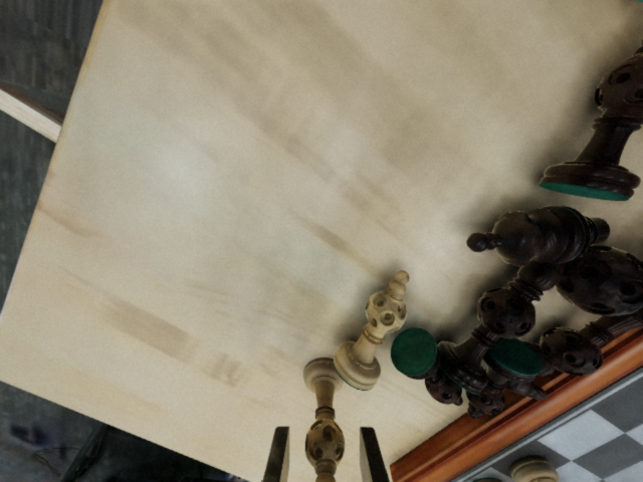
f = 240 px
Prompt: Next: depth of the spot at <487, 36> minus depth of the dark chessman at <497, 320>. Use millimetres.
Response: -27 millimeters

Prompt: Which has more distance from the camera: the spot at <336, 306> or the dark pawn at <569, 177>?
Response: the spot at <336, 306>

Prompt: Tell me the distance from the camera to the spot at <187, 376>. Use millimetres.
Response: 168 millimeters

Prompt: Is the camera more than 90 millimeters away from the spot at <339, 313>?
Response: yes

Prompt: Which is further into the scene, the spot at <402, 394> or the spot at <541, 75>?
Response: the spot at <402, 394>

